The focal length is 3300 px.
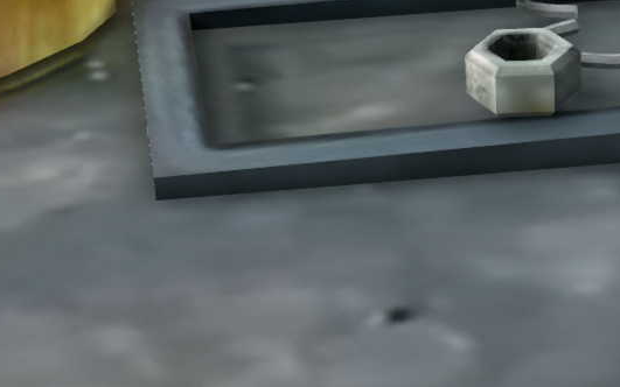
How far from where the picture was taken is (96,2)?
1.671 ft

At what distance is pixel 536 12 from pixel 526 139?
40mm

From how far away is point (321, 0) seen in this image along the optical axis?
0.51 meters

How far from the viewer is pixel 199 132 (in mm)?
473

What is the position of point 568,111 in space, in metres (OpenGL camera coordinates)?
(0.037, 0.012, -0.473)

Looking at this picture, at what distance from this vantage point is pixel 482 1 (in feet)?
1.69

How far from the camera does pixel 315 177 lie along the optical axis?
1.523ft

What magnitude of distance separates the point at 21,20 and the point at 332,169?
62mm

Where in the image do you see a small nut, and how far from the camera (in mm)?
[549, 70], 468 mm

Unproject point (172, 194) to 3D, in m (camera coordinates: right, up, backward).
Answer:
(-0.019, 0.000, -0.463)

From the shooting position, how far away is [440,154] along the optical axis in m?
0.46

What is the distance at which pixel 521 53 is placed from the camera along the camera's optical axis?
1.569ft

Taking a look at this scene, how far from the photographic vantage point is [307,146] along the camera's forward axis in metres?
0.47
